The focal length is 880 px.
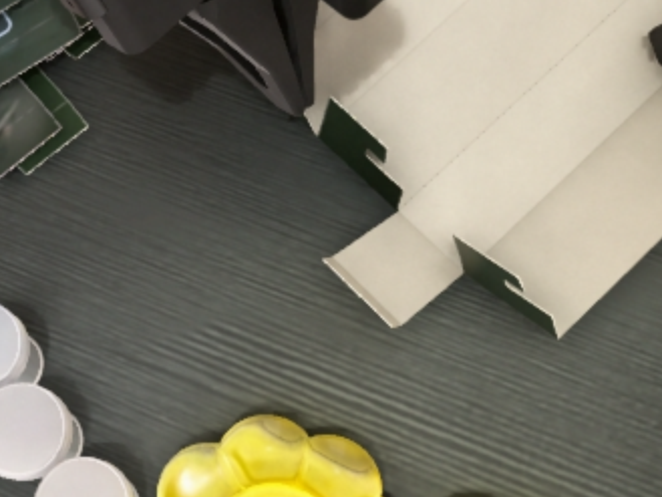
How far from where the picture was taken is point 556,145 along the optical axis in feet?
1.089

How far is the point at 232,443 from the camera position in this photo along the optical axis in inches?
11.06

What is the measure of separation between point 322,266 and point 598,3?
0.146 meters

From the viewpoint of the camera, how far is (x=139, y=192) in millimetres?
322

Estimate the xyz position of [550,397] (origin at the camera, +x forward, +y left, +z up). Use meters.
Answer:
(0.306, -0.073, -0.050)

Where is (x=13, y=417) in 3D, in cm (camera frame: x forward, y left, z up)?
(25.9, 9.7, -5.2)

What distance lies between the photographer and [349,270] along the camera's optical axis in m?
0.292

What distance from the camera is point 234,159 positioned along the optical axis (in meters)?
0.328

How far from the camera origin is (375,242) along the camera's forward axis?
30.6 centimetres

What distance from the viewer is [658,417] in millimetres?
305

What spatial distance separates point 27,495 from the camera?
0.287 metres

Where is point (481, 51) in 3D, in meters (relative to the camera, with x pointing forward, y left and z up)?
(0.341, -0.055, 0.073)

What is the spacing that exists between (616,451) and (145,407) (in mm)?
157

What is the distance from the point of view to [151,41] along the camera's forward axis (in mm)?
234

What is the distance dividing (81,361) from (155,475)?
0.048m

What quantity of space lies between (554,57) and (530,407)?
130 mm

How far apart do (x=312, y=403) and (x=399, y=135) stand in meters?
0.103
